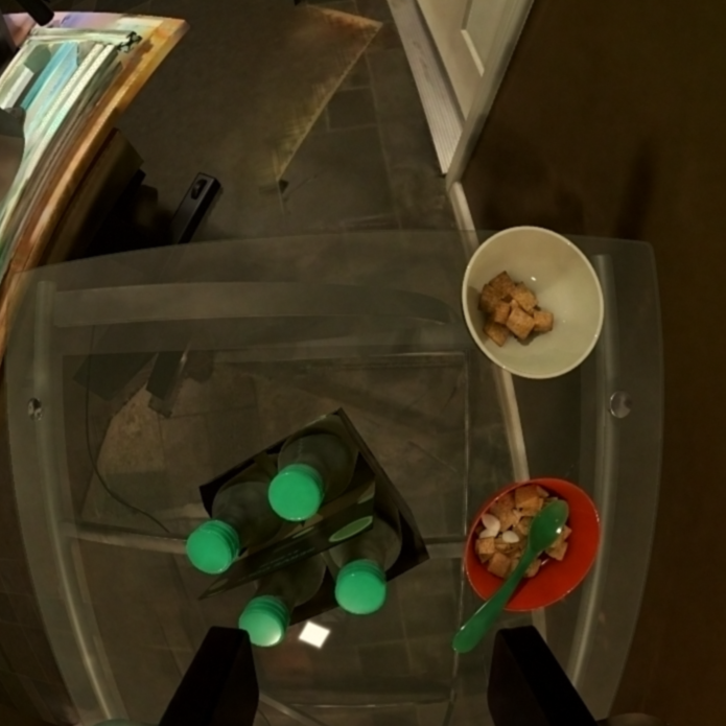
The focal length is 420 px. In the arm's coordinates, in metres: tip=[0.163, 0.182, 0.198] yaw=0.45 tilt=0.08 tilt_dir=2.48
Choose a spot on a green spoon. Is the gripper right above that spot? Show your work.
Green spoon: pixel (464, 638)
Going straight down, the gripper lands at: (376, 441)
Offset right in the picture ≈ 0.072 m
Offset up in the picture ≈ -0.159 m
Picture right, in the arm's axes = (cos(yaw), sin(yaw)) = (cos(0.45), sin(0.45)) = (0.900, 0.435)
Picture up, in the arm's axes = (-sin(yaw), cos(yaw)) = (-0.435, 0.900)
Move = offset right × picture right + offset up × picture up = 0.072 × (0.900, 0.435) + (-0.159) × (-0.435, 0.900) = (0.134, -0.112) m
New position = tip + move = (0.163, 0.182) + (0.134, -0.112) = (0.297, 0.070) m
Distance to move = √(0.134² + (-0.112)²) = 0.175 m
Lined up (within 0.02 m)? 0.175 ≥ 0.02, so no
